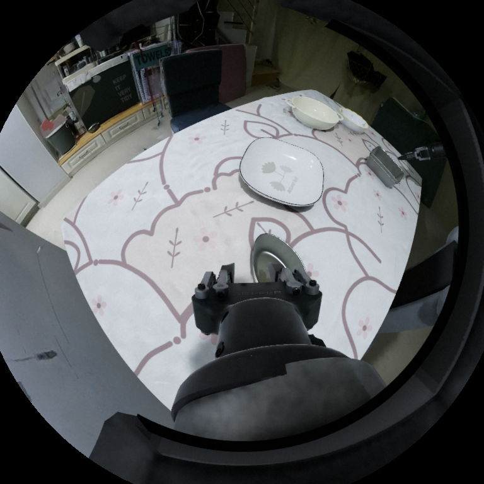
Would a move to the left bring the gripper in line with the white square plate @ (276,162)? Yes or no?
no
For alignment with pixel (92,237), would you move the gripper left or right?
left
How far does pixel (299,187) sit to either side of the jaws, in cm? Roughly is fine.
right by 12 cm
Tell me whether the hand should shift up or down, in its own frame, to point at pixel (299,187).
up
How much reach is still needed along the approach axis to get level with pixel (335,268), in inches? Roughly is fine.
4 in
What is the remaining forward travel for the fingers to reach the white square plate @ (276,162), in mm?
204 mm
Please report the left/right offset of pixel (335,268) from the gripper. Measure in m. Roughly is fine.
right by 0.18 m
